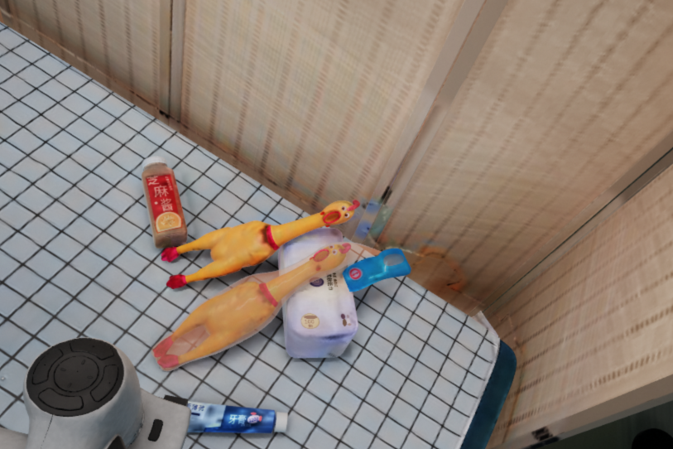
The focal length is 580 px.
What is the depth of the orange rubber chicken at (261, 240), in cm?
97.2
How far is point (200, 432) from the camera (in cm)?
85.2
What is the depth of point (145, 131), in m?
1.086
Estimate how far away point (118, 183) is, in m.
1.017
